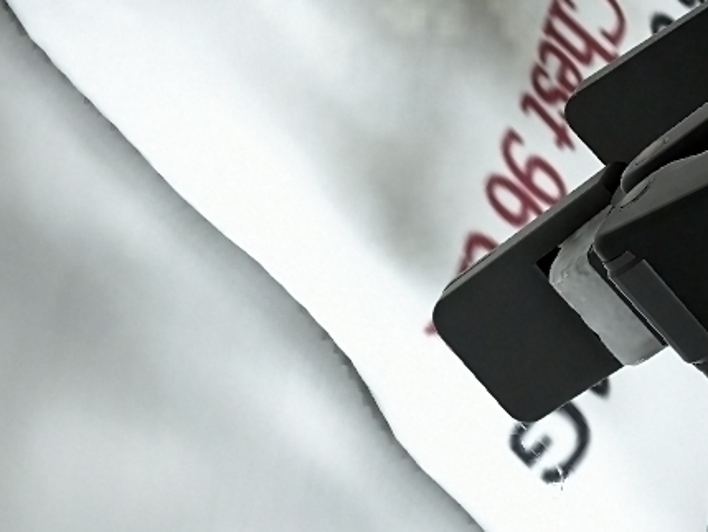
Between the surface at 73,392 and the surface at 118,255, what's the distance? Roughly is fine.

About 3 cm.

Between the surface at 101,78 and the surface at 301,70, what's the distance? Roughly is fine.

About 3 cm.

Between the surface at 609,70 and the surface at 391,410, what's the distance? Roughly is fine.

About 6 cm.

